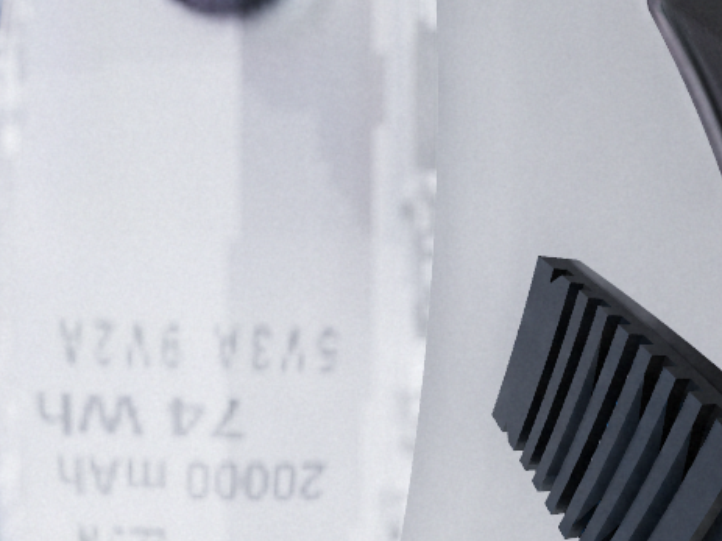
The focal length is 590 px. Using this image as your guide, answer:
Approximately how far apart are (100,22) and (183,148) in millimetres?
22

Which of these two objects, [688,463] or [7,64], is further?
[7,64]

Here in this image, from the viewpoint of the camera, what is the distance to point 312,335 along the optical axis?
8.2cm

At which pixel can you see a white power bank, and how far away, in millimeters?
(242, 460), 81 millimeters

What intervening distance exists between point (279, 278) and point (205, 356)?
0.01 m

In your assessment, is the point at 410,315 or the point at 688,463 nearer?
the point at 688,463

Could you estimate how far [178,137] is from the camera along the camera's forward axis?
0.249 ft

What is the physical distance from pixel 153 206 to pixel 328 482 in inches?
1.88

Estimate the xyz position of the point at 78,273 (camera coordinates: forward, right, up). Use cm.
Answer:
(7.3, -3.8, 0.0)

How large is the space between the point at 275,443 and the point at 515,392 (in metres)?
0.04

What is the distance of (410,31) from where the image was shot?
8.4 cm

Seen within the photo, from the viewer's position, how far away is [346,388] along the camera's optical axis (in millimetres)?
84

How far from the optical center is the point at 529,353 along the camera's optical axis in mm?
73

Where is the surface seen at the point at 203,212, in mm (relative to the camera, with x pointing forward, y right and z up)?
(77, -21, 8)

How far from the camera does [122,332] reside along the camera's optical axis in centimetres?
7.5

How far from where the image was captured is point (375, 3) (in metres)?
0.08

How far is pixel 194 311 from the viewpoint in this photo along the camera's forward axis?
78mm
